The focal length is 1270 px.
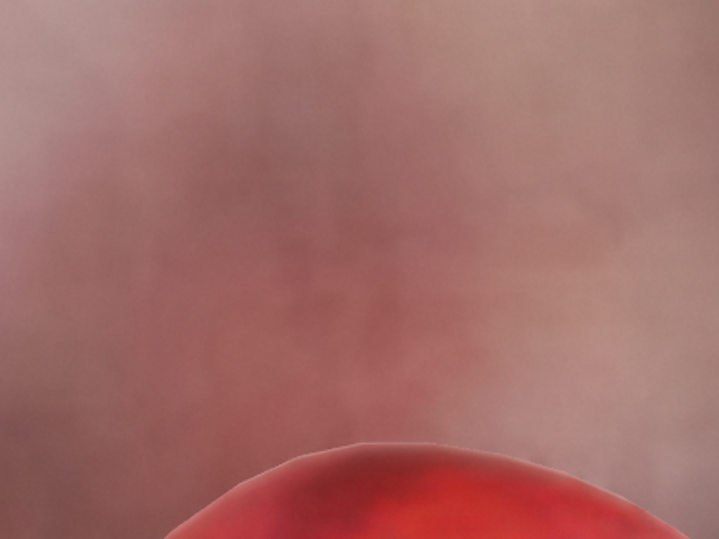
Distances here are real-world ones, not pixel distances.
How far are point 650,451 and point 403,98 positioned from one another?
0.186ft

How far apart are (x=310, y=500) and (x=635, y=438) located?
8.6 cm

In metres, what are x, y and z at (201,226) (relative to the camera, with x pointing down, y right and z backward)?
(-0.005, -0.020, -0.158)

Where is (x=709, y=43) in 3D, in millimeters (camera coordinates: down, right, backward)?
(-28, 43, -155)

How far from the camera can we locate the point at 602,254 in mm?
160

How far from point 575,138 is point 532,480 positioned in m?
0.073

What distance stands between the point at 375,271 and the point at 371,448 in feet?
0.209

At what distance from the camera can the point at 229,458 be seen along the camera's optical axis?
0.540 feet

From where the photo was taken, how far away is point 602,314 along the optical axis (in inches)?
6.38

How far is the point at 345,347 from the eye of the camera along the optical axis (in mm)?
162

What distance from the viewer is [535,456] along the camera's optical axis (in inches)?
6.54

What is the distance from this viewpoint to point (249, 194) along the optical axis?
0.515 ft

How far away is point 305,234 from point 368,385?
21 mm

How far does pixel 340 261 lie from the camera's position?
15.9 centimetres

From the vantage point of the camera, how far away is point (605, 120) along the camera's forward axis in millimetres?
156

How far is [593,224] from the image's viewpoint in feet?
0.522

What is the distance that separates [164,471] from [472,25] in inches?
2.70

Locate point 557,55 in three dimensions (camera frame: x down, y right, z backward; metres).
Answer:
(-0.026, 0.024, -0.154)
